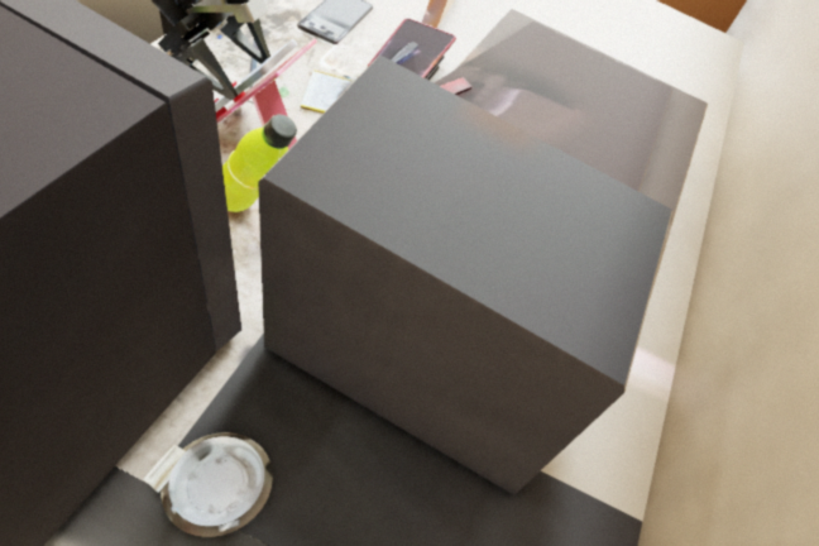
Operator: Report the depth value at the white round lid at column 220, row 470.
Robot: Approximately 62.0cm
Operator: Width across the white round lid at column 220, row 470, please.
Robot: Approximately 8.5cm
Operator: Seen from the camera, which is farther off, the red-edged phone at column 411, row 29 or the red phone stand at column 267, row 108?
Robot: The red-edged phone
